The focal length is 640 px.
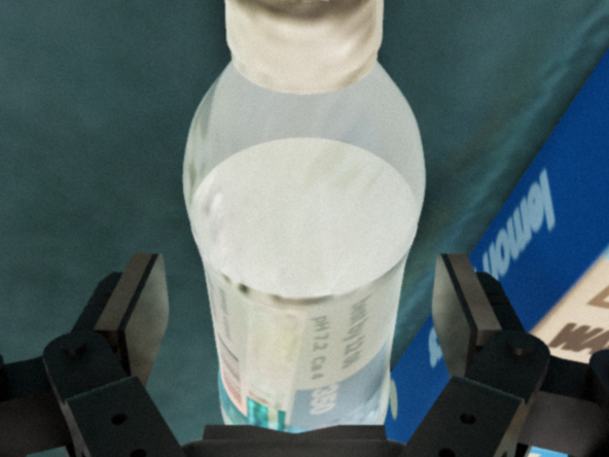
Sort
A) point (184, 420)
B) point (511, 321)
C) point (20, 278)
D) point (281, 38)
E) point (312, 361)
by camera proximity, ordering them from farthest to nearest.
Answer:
point (184, 420) > point (20, 278) > point (312, 361) > point (511, 321) > point (281, 38)

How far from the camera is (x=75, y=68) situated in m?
0.170

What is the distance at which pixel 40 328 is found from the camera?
0.256 m

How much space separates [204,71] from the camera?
171mm

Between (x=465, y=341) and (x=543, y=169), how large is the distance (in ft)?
0.224

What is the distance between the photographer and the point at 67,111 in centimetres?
18.1

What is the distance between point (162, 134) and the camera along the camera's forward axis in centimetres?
18.6

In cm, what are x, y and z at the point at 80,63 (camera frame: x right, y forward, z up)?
(-5.9, 16.9, 4.3)

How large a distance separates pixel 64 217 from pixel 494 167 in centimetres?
13.7

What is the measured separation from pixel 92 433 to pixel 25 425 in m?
0.033

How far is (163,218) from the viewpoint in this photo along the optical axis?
0.211 m

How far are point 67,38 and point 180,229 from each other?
0.236 feet

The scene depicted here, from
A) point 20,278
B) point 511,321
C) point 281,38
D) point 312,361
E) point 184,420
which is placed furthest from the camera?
point 184,420

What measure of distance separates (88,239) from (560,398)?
0.157 metres

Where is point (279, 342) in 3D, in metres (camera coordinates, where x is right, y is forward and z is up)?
(-0.006, 0.161, -0.028)

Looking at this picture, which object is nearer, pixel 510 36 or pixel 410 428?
pixel 510 36

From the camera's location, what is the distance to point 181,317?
0.249 metres

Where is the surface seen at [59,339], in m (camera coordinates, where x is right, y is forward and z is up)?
(-0.050, 0.131, -0.022)

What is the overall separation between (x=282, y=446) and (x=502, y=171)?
121 millimetres

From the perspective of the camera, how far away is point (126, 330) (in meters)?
0.136

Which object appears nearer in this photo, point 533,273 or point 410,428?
point 533,273

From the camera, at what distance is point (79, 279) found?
0.234m
